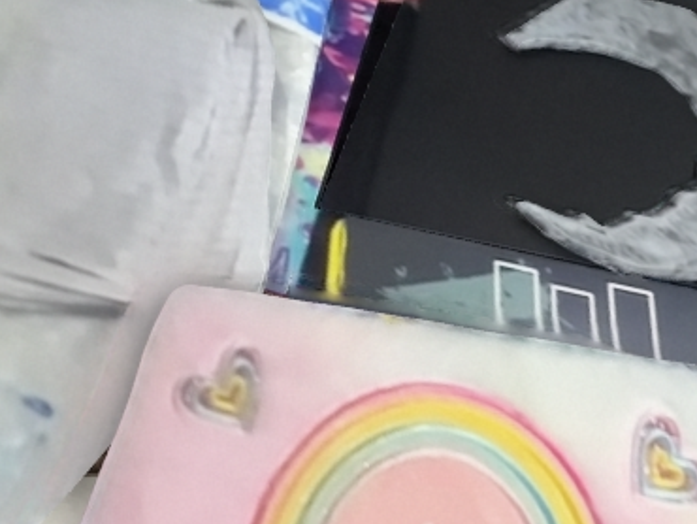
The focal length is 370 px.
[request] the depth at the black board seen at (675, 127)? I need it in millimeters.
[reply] 180 millimetres
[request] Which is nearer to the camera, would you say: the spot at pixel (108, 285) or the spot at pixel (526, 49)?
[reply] the spot at pixel (108, 285)
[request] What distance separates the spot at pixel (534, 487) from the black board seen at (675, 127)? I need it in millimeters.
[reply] 195 millimetres
